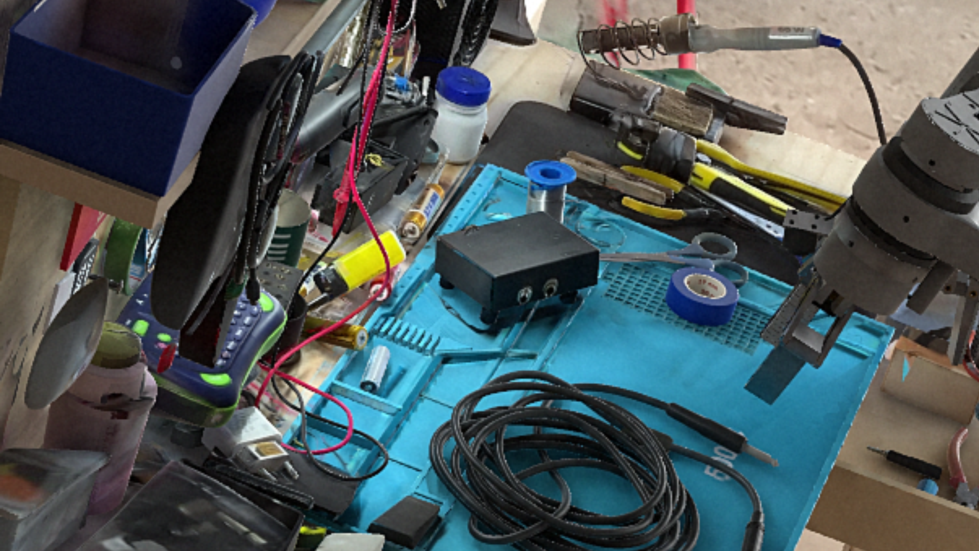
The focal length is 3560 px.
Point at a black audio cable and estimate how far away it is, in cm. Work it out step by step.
Position in the image: (614, 441)
Edges: (435, 432), (696, 509)
Size in the image = √((696 − 435)² + (509 − 432)²) = 272 px
True size ≈ 19.2 cm
Depth = focal length × true size ÷ size in the image = 3560 × 19.2 ÷ 272 = 251.3 cm
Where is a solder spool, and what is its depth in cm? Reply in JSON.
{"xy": [546, 174], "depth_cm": 276.4}
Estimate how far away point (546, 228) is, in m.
2.69
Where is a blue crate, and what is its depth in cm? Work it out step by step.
Position in the image: (98, 15)
Edges: (13, 25), (220, 102)
Size in the image = √((220 − 13)² + (102 − 25)²) = 221 px
True size ≈ 13.4 cm
Depth = focal length × true size ÷ size in the image = 3560 × 13.4 ÷ 221 = 215.9 cm
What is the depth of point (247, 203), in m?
2.19
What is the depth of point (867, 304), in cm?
216.0
